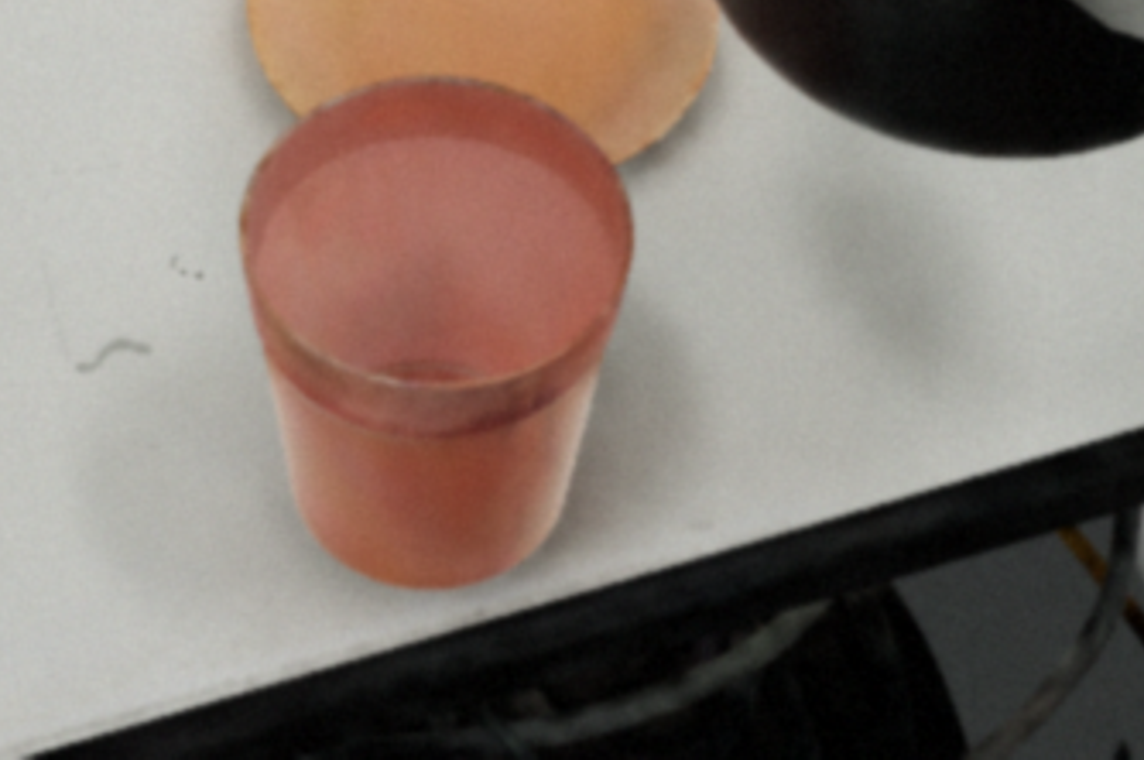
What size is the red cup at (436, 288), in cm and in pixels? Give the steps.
Actual span ≈ 10.3 cm
Edges: (436, 75), (436, 587)
Apparent span = 587 - 75 = 512 px
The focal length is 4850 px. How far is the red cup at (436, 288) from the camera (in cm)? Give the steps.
Distance from the camera = focal length × actual span / apparent span = 4850 × 10.3 / 512 = 97.6 cm
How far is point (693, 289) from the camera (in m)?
1.03
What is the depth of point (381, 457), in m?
0.93
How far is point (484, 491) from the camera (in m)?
0.94
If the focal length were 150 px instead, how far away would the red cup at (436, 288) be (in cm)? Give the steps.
Distance from the camera = focal length × actual span / apparent span = 150 × 10.3 / 512 = 3.0 cm
